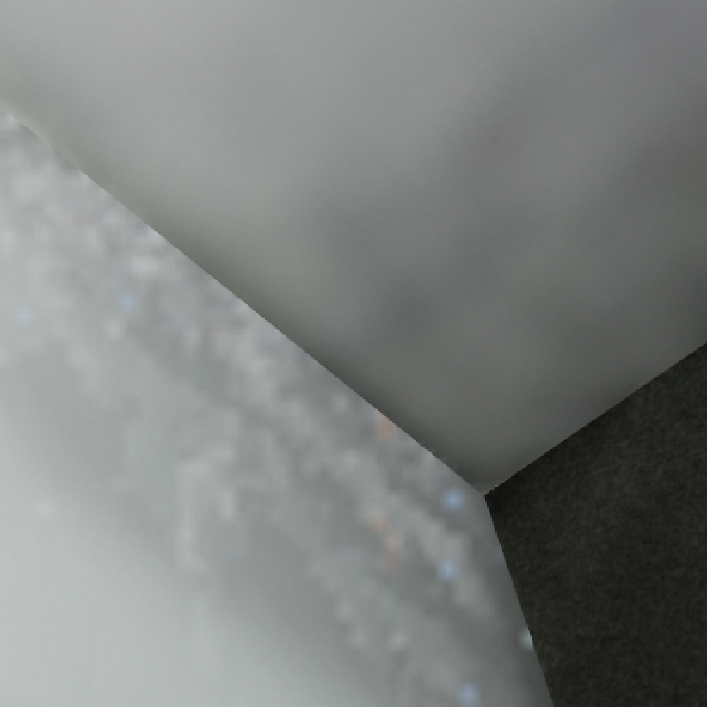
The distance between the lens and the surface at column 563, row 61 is 7.8 feet.
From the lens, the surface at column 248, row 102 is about 7.7 feet away.
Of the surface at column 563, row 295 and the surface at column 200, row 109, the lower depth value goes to the surface at column 200, row 109.
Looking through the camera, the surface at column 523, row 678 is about 8.5 feet away.
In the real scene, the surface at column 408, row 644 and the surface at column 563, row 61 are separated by 4.2 feet, point to point.
